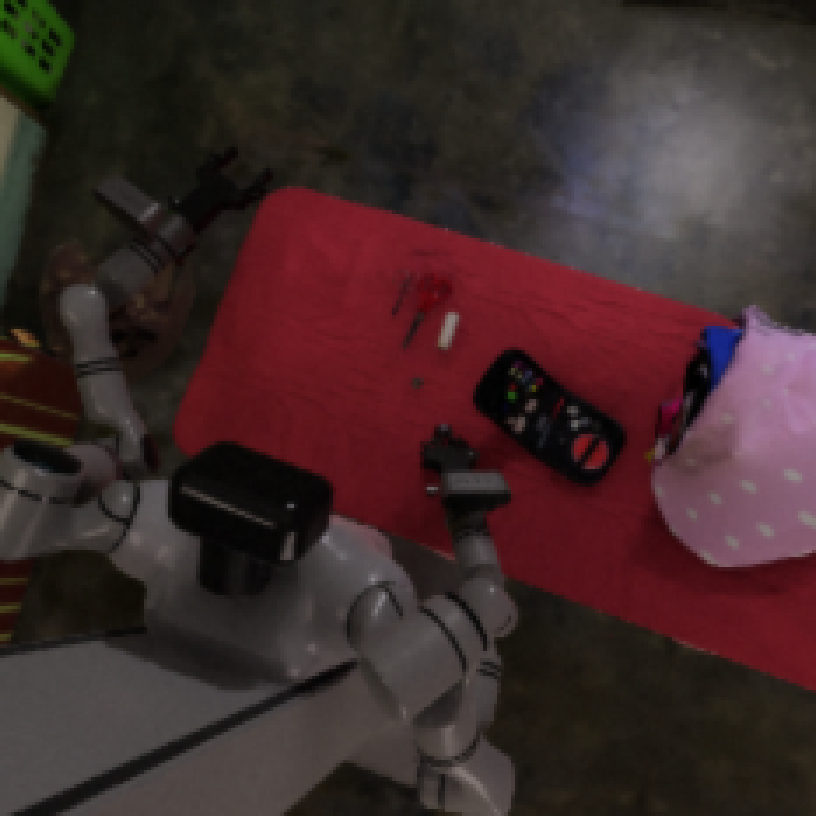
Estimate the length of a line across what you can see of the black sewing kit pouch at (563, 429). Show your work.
Real span ≈ 26.1 cm
Edges: (483, 371), (612, 465)
Span in pixels = √((612 − 483)² + (465 − 371)²) = 160 px
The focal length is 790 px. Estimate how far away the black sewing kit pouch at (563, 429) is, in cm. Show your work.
Distance from the camera = focal length × real span / span in pixels = 790 × 26.1 / 160 = 128.9 cm
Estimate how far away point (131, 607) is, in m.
2.040
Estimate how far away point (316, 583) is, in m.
0.841
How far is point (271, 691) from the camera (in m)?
0.820
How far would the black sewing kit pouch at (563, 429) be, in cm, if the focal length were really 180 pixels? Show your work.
Distance from the camera = focal length × real span / span in pixels = 180 × 26.1 / 160 = 29.4 cm
